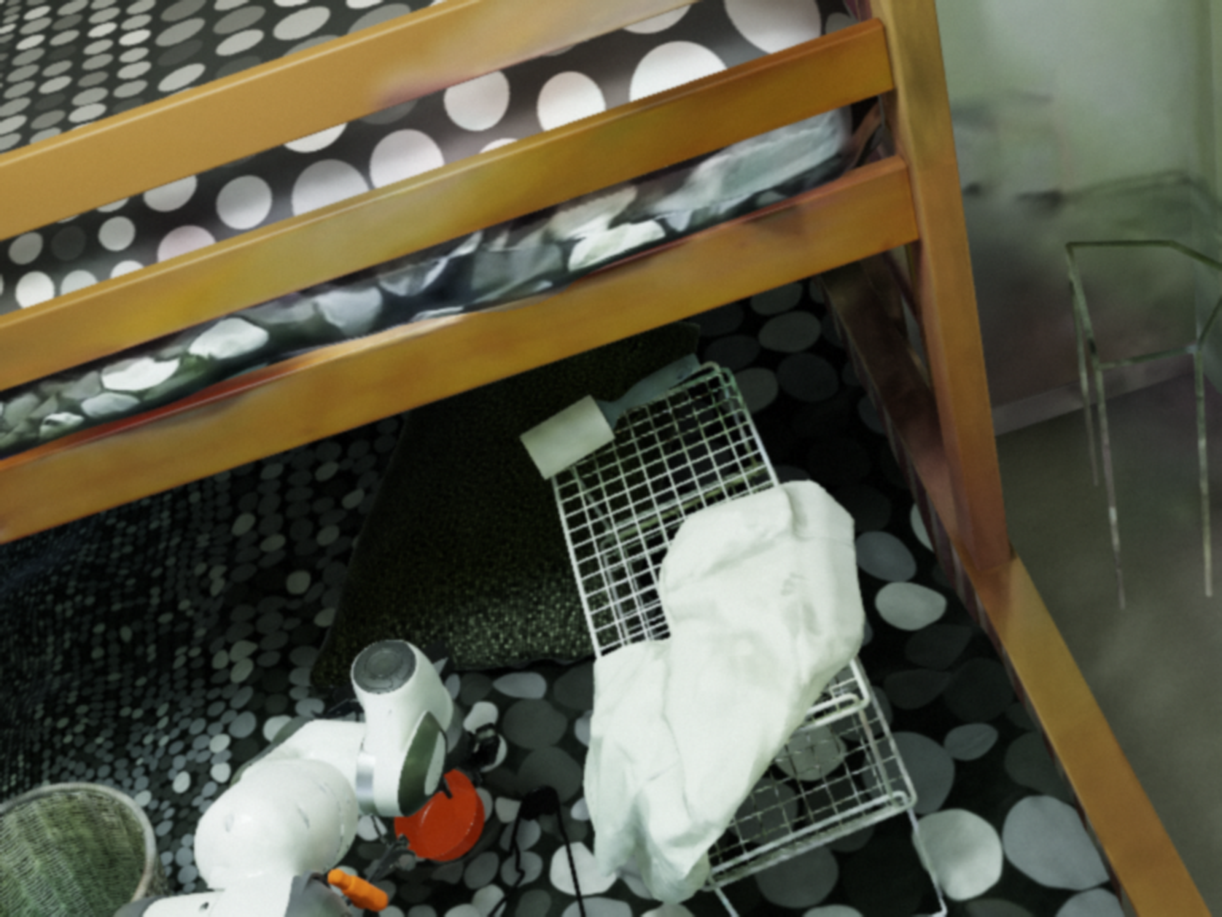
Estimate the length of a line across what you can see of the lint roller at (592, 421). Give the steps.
Actual span ≈ 23.3 cm
Opposite edges: (531, 458), (697, 359)
Span in the image = sqrt((697 - 531)^2 + (458 - 359)^2) = 193 px
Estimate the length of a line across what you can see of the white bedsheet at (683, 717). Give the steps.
Actual span ≈ 44.9 cm
Opposite edges: (595, 851), (831, 496)
Span in the image = sqrt((831 - 595)^2 + (851 - 496)^2) = 426 px
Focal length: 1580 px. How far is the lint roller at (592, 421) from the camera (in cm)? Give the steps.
Depth = focal length * actual span / span in the image = 1580 * 23.3 / 193 = 190.7 cm
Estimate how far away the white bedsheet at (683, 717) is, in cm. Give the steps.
Depth = focal length * actual span / span in the image = 1580 * 44.9 / 426 = 166.5 cm
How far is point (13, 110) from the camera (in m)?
1.745
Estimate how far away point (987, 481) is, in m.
1.785
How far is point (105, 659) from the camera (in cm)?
239.7
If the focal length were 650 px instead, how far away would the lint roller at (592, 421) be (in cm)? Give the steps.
Depth = focal length * actual span / span in the image = 650 * 23.3 / 193 = 78.5 cm
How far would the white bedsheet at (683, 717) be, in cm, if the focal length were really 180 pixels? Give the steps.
Depth = focal length * actual span / span in the image = 180 * 44.9 / 426 = 19.0 cm
